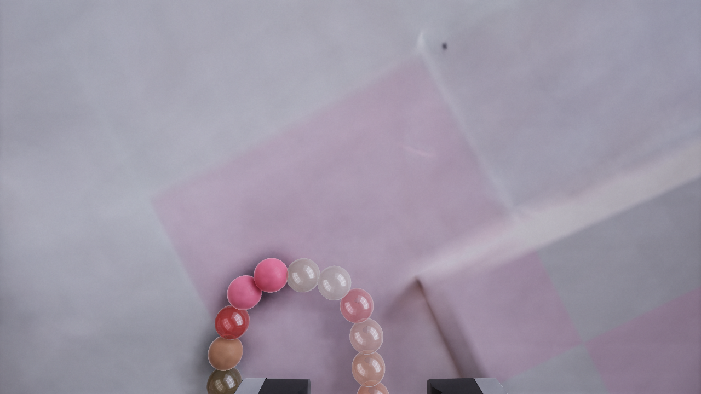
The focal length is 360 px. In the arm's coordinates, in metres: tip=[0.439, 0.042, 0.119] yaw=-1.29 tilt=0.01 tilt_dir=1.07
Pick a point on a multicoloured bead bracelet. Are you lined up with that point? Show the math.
Multicoloured bead bracelet: pixel (228, 317)
Spot straight below the gripper: (367, 354)
Offset right in the image: about -0.041 m
Offset up in the image: about 0.012 m
Image right, in the arm's axes = (cos(yaw), sin(yaw)) = (cos(-1.29), sin(-1.29)) = (0.277, -0.961)
Image up, in the arm's axes = (-sin(yaw), cos(yaw)) = (0.961, 0.277)
Move = offset right * image right + offset up * image up = -0.041 * (0.277, -0.961) + 0.012 * (0.961, 0.277) = (0.000, 0.043) m
New position = tip + move = (0.439, 0.042) + (0.000, 0.043) = (0.439, 0.085) m
Distance to move = sqrt(0.000^2 + 0.043^2) = 0.043 m
Lined up (within 0.02 m)? 0.043 >= 0.02, so no
